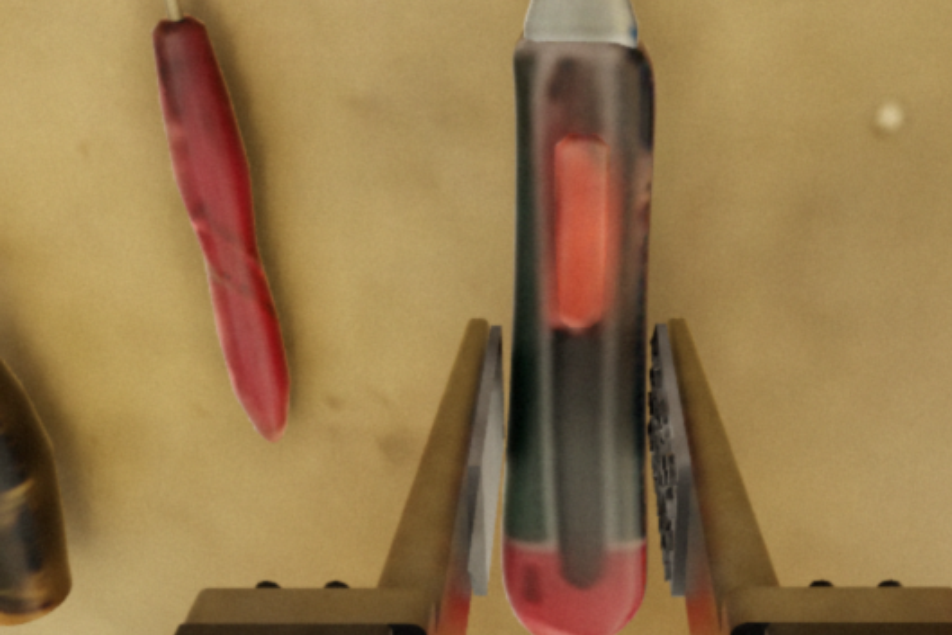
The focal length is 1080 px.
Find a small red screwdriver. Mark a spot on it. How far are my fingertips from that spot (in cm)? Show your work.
Where the fingertips would meet: at (577, 379), depth ≈ 20.8 cm
Small red screwdriver: at (207, 160), depth ≈ 22.4 cm
Forward = object depth − fingertip depth = 22.4 − 20.8 = 1.6 cm
Right of the fingertips ≈ -7.7 cm
Down from the fingertips ≈ -4.5 cm
Total distance = √(forward² + right² + down²) = √(1.6² + (-7.7)² + (-4.5)²) = 9.1 cm
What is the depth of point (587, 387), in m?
0.190
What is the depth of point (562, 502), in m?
0.204
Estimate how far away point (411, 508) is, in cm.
14.7
